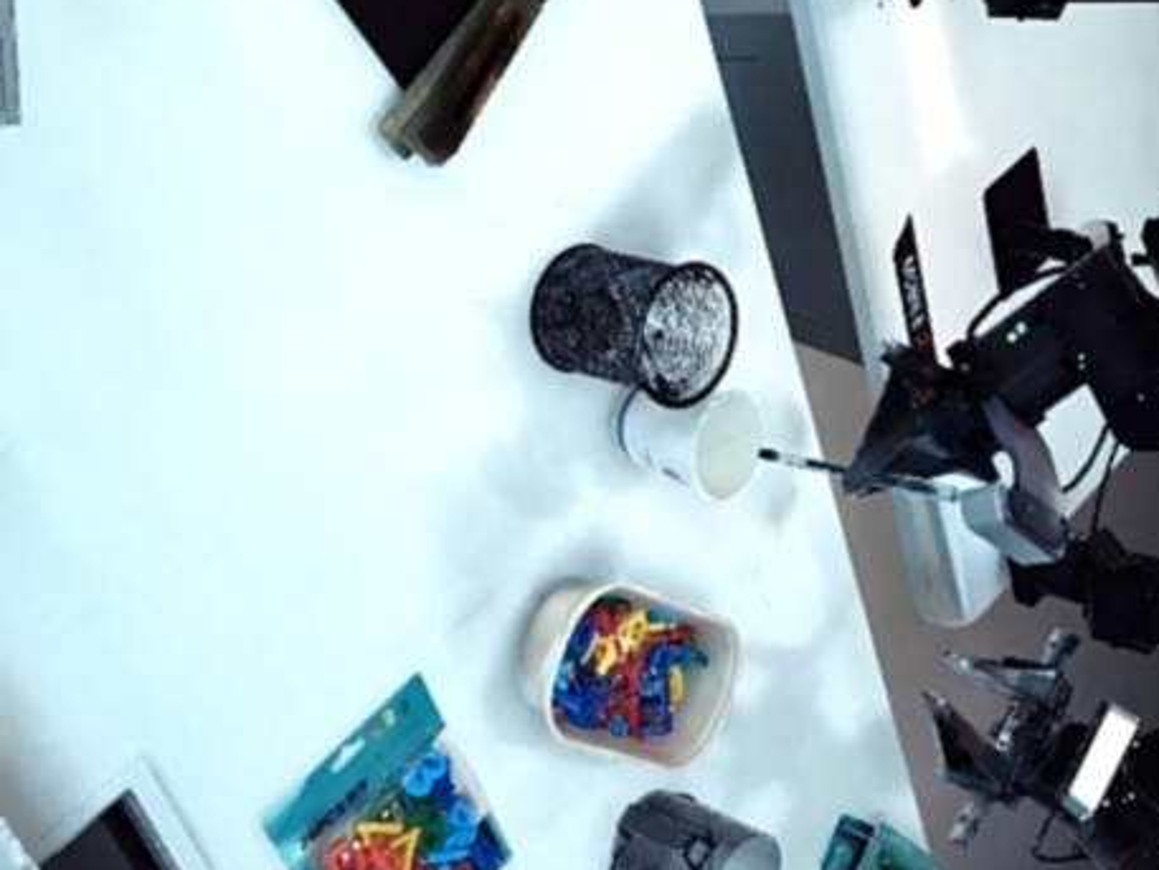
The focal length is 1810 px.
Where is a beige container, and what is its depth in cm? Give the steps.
Position in the image: (718, 688)
Edges: (596, 753), (659, 593)
Apparent span = √((659 - 596)² + (753 - 593)²) = 172 px
Real span ≈ 11.0 cm
Depth = focal length × real span / apparent span = 1810 × 11.0 / 172 = 115.8 cm
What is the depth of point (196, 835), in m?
0.998
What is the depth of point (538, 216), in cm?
110.2
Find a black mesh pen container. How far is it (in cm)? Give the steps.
Position in the image: (569, 325)
Edges: (535, 284), (734, 351)
Apparent span = √((734 - 535)² + (351 - 284)²) = 210 px
Real span ≈ 12.9 cm
Depth = focal length × real span / apparent span = 1810 × 12.9 / 210 = 111.2 cm
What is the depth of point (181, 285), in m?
0.920
